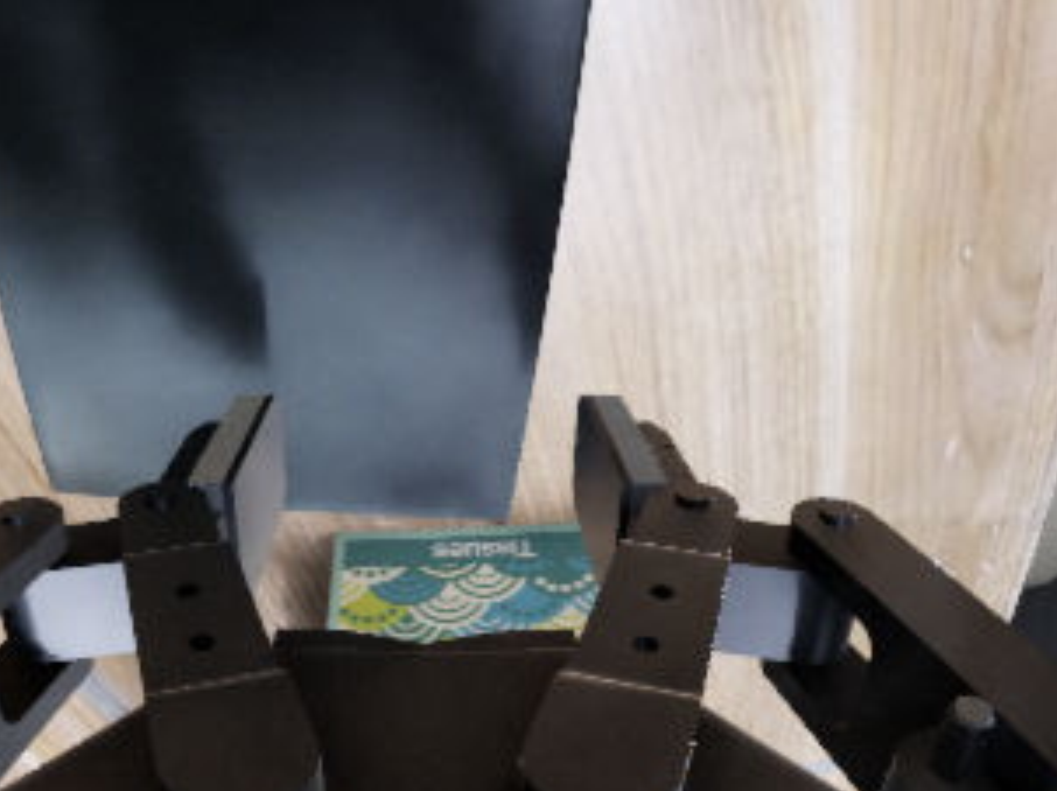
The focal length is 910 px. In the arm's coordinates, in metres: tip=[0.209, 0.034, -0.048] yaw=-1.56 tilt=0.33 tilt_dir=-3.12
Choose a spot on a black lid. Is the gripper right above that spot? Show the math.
Black lid: pixel (218, 78)
Going straight down, the gripper lands at: (428, 343)
Gap right in the image ≈ -0.035 m
Gap up in the image ≈ 0.056 m
Image right, in the arm's axes = (cos(yaw), sin(yaw)) = (cos(-1.56), sin(-1.56)) = (0.011, -1.000)
Image up, in the arm's axes = (-sin(yaw), cos(yaw)) = (1.000, 0.011)
Move = gap right · image right + gap up · image up = -0.035 · (0.011, -1.000) + 0.056 · (1.000, 0.011) = (0.056, 0.036) m
Target = tip + move = (0.209, 0.034) + (0.056, 0.036) = (0.265, 0.070) m
Length of the move = √(0.056² + 0.036²) = 0.067 m
Lined up (within 0.02 m)? 0.067 ≥ 0.02, so no
